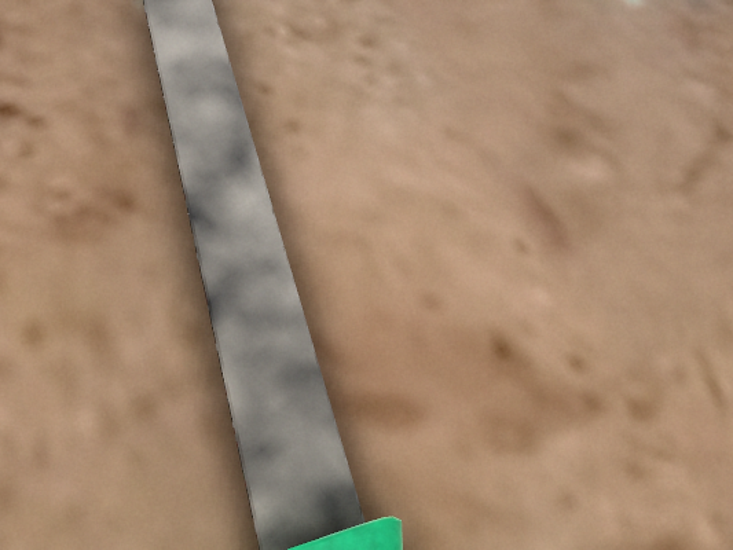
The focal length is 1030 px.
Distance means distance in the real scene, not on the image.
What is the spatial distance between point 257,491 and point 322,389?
23 millimetres

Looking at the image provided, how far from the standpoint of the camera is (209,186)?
20.7cm

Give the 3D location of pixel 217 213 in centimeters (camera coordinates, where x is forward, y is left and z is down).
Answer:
(20.5, 3.0, -1.2)

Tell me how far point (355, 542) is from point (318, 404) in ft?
0.093

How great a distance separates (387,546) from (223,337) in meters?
0.049

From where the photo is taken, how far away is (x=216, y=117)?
0.703 ft

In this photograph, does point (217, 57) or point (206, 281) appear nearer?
point (206, 281)

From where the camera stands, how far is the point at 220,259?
201 millimetres

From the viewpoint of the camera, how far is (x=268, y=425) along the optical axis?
7.44 inches

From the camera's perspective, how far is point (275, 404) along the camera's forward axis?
19.1cm

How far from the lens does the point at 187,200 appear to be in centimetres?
20.5

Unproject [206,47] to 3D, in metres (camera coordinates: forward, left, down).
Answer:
(0.221, 0.034, -0.049)

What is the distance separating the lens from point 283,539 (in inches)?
7.12

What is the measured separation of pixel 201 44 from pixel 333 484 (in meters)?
0.099

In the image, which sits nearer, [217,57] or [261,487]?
[261,487]

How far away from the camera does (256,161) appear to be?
0.696 ft
